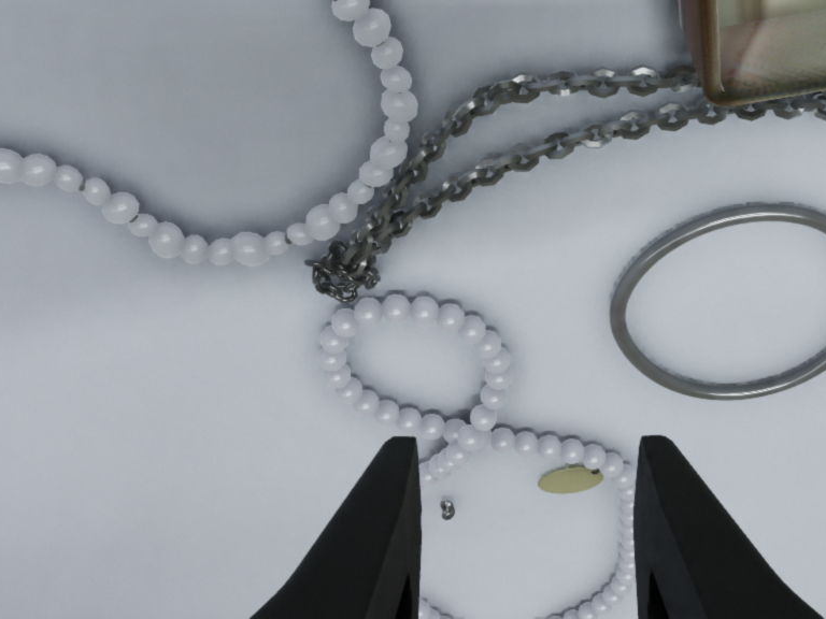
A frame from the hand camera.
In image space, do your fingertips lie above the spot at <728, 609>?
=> yes
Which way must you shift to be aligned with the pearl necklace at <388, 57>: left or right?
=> left
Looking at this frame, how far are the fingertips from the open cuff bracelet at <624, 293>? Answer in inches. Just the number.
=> 5.7
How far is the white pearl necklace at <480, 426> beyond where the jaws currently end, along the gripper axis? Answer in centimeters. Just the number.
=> 12.6
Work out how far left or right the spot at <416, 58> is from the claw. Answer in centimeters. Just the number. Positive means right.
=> -2.0
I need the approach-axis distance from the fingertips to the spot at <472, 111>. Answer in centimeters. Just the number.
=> 11.9
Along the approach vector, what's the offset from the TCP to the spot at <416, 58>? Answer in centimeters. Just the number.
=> 11.9
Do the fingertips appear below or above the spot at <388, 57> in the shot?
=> below
